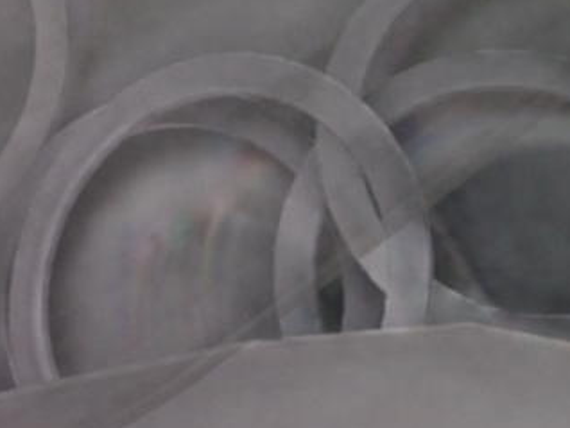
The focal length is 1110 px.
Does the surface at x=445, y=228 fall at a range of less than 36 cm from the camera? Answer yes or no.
yes
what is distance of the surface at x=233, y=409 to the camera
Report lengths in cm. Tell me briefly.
Estimated at 8.9 cm.
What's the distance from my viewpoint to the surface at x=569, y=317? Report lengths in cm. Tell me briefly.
I'd estimate 13.2 cm.
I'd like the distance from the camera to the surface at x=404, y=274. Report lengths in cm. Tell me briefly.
Close to 13.5 cm.
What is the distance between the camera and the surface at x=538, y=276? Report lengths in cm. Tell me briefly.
Depth: 14.0 cm.
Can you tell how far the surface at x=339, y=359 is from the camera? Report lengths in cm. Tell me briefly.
That's 9.4 cm.
